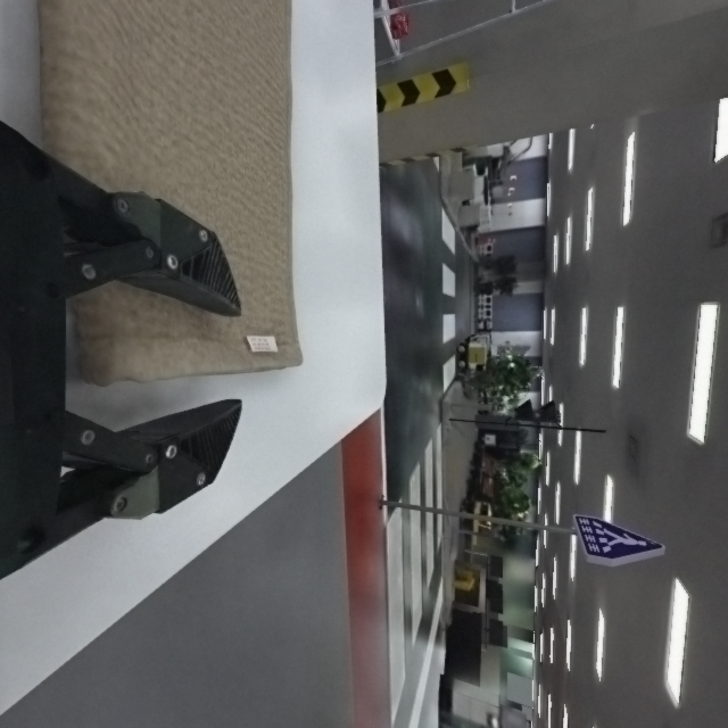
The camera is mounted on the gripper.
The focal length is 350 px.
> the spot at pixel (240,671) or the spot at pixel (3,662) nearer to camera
Of the spot at pixel (240,671) and the spot at pixel (3,662), the shallower in depth is the spot at pixel (3,662).
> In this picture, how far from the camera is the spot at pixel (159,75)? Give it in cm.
The spot at pixel (159,75) is at a depth of 17.3 centimeters.
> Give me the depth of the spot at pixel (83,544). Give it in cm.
The spot at pixel (83,544) sits 15.1 centimeters from the camera.
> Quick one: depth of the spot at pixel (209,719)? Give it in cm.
From where the picture was taken, the spot at pixel (209,719) is about 125.7 centimeters away.
